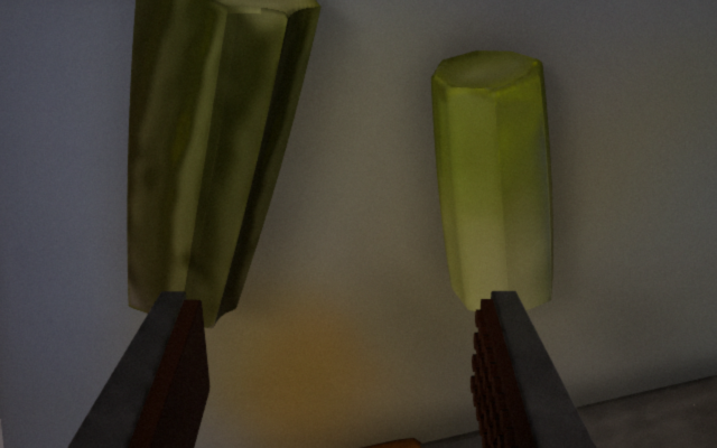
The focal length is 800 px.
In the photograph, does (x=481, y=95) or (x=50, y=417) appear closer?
(x=481, y=95)

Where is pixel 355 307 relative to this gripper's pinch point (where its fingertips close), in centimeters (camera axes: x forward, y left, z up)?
(9.1, -0.3, -0.4)

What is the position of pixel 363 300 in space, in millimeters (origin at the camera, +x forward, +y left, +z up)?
(241, -2, -23)

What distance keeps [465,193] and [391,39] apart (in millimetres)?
42

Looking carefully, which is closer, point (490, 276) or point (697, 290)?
point (490, 276)

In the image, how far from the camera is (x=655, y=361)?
0.252m

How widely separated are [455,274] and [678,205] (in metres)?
0.066

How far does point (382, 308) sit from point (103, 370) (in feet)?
0.303

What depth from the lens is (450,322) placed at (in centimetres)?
24.5

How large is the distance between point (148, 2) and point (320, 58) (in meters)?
0.048

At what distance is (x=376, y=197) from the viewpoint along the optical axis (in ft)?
0.727

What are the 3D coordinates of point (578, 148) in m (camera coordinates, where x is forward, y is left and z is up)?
(0.213, -0.058, 0.020)

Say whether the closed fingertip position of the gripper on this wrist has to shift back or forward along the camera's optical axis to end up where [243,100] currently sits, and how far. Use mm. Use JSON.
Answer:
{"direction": "forward", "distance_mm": 25}

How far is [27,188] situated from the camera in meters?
0.221

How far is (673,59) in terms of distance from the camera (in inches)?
7.88

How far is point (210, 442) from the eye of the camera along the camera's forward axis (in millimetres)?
274

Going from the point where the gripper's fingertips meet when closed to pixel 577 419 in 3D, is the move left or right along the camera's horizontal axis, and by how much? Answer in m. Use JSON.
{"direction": "right", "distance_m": 0.034}

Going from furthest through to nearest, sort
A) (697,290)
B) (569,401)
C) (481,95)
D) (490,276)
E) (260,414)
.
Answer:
1. (260,414)
2. (697,290)
3. (490,276)
4. (481,95)
5. (569,401)

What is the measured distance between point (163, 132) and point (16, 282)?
0.290 feet

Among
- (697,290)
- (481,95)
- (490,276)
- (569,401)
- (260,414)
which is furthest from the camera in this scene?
(260,414)

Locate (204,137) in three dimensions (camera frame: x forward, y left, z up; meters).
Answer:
(0.177, 0.034, 0.019)

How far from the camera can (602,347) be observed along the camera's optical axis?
25.0 centimetres

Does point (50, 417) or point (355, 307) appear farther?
point (50, 417)

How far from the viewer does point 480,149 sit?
186 mm

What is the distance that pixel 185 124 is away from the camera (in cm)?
17.9

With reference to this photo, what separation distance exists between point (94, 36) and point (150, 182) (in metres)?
0.040

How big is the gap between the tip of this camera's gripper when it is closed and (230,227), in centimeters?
5.6
